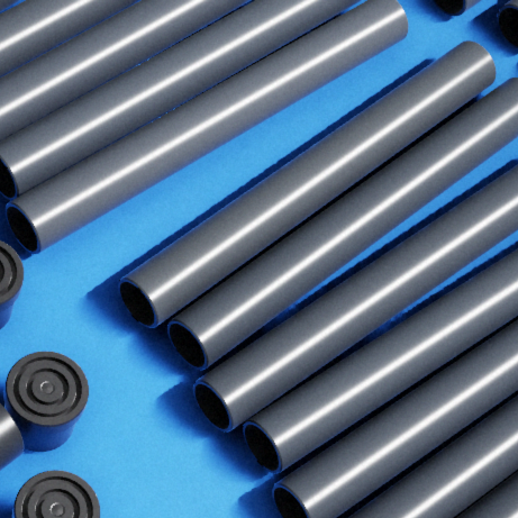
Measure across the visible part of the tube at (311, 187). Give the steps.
True span ≈ 2.5 cm
Edge pixels: (292, 159), (324, 205)
Apparent span = sqrt((324 - 292)^2 + (205 - 159)^2) = 56 px
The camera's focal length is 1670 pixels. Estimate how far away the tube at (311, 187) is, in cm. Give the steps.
Distance = focal length * true span / apparent span = 1670 * 2.5 / 56 = 74.6 cm
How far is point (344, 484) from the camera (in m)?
0.669
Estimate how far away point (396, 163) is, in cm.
75.4
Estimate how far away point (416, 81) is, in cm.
77.7
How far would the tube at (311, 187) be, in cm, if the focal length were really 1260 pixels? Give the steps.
Distance = focal length * true span / apparent span = 1260 * 2.5 / 56 = 56.2 cm
